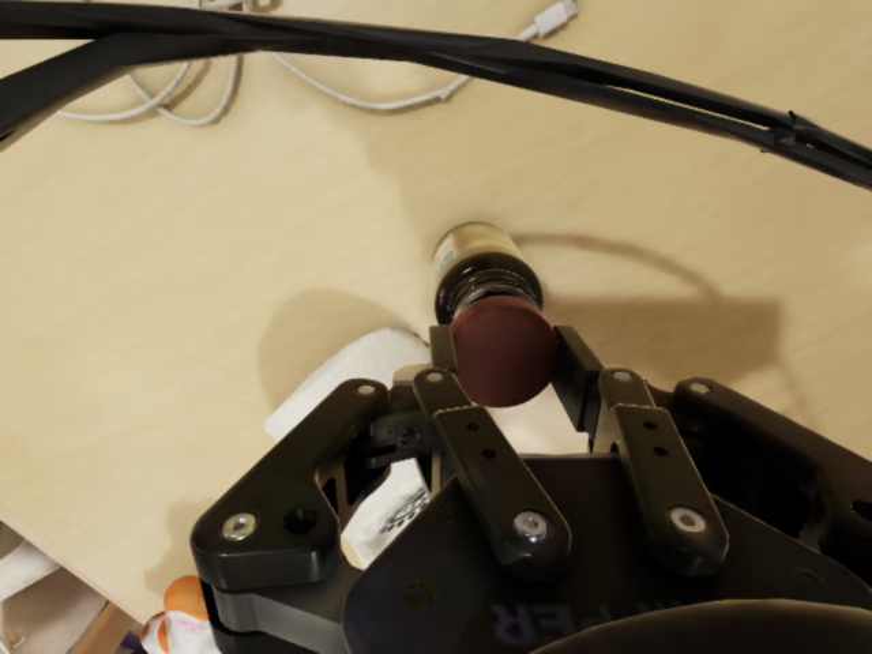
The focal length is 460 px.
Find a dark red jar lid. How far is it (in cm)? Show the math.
Pixel: (503, 364)
Opposite edges: (498, 295), (515, 406)
Span in the image = √((515 − 498)² + (406 − 295)²) = 112 px
True span ≈ 4.1 cm
Depth = focal length × true span ÷ span in the image = 460 × 4.1 ÷ 112 = 16.8 cm
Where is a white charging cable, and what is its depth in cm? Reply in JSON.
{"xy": [220, 106], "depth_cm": 21.7}
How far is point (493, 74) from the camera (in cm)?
7.9
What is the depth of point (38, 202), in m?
0.236
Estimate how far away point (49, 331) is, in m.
0.266
